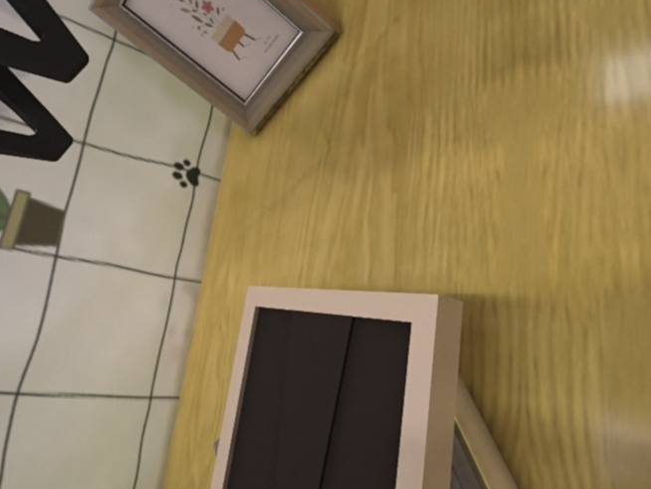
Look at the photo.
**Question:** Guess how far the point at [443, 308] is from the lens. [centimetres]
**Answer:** 20.0 cm.

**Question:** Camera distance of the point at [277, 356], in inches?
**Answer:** 10.7 in.

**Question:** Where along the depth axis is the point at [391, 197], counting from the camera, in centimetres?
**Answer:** 33.5 cm.

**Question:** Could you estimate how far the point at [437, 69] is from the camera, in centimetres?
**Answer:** 33.0 cm.

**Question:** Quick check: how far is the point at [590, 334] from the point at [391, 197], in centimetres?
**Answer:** 15.3 cm.

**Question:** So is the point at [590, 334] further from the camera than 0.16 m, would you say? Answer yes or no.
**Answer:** Yes.

